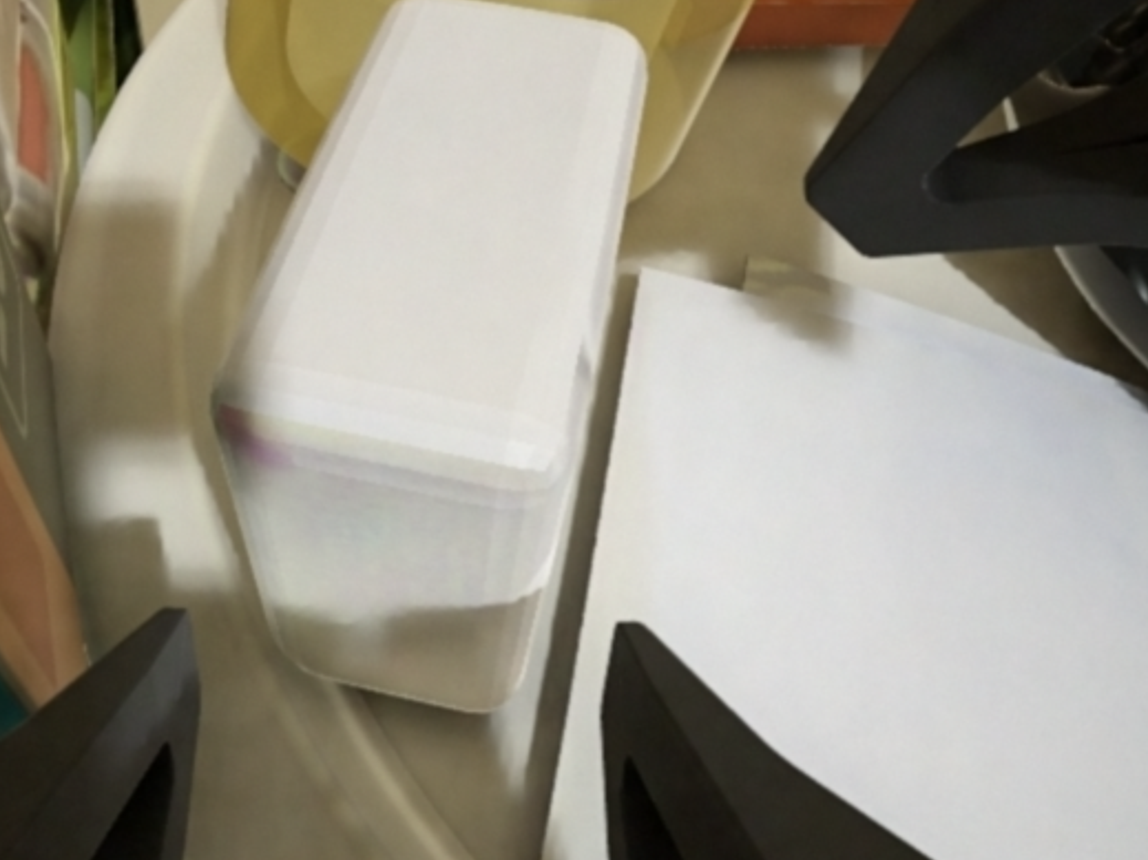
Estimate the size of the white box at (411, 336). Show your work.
Physical size ≈ 9.7 cm
Endpoints: (342, 682), (479, 0)
Size in the image = sqrt((479 - 342)^2 + (682 - 0)^2) = 696 px
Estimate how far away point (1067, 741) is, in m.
0.157
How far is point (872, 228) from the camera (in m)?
0.129
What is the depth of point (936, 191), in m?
0.122
